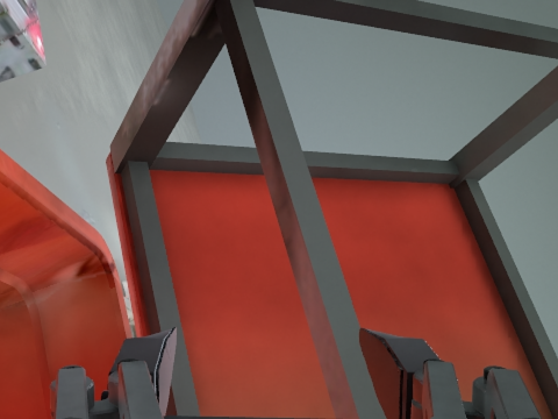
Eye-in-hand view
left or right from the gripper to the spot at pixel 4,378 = left
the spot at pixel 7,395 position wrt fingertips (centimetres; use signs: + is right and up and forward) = (-19.0, -15.2, 32.0)
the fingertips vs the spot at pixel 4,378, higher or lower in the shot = higher
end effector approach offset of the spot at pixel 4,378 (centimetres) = 32.7
